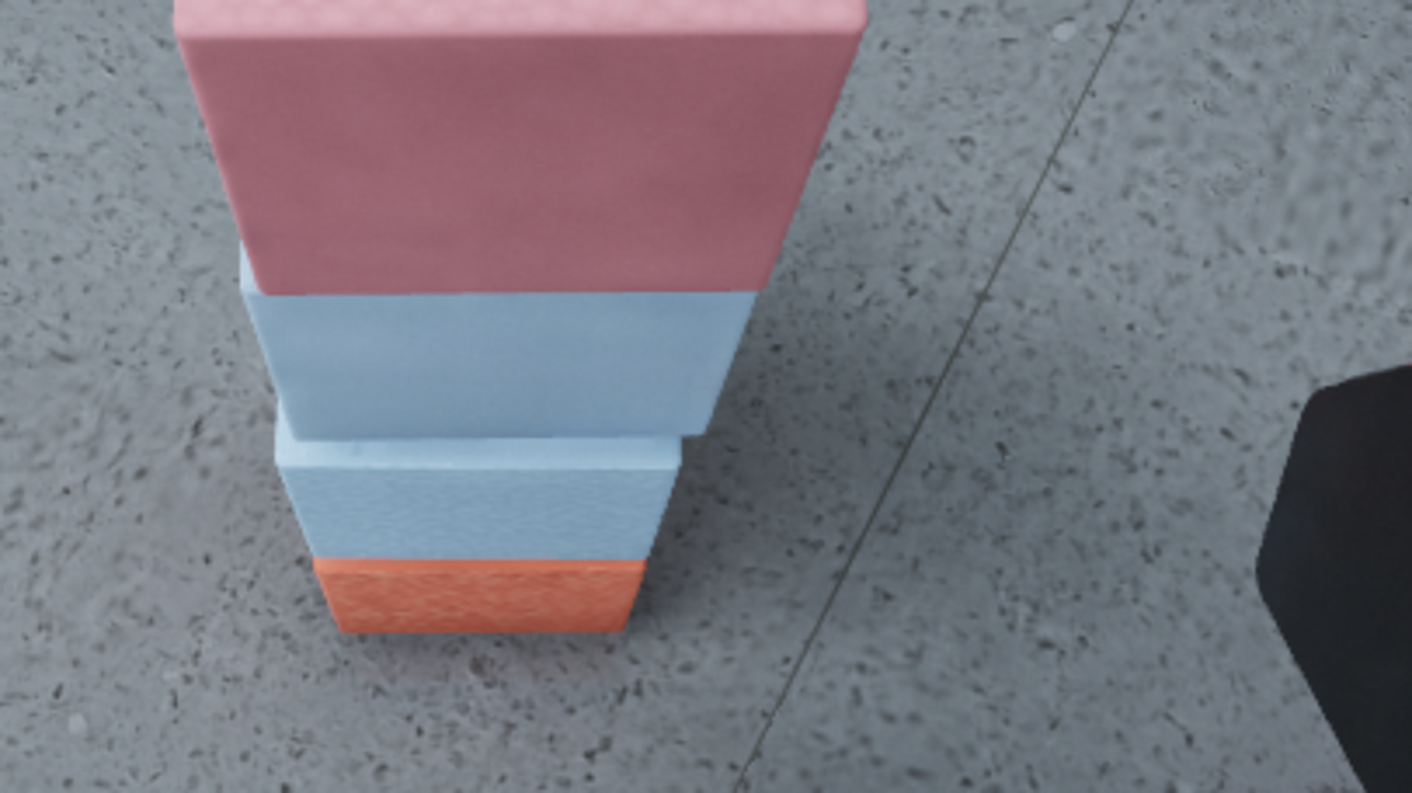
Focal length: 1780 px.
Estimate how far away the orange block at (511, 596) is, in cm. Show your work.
Actual size ≈ 5.4 cm
Opposite edges: (323, 594), (636, 598)
Size in pixels = √((636 - 323)² + (598 - 594)²) = 313 px
Depth = focal length × actual size / size in pixels = 1780 × 5.4 / 313 = 30.7 cm
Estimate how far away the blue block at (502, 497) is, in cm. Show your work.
Actual size ≈ 5.6 cm
Opposite edges: (282, 480), (663, 510)
Size in pixels = √((663 - 282)² + (510 - 480)²) = 382 px
Depth = focal length × actual size / size in pixels = 1780 × 5.6 / 382 = 26.1 cm
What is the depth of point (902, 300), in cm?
36.5
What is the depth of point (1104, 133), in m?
0.379
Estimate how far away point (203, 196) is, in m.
0.373
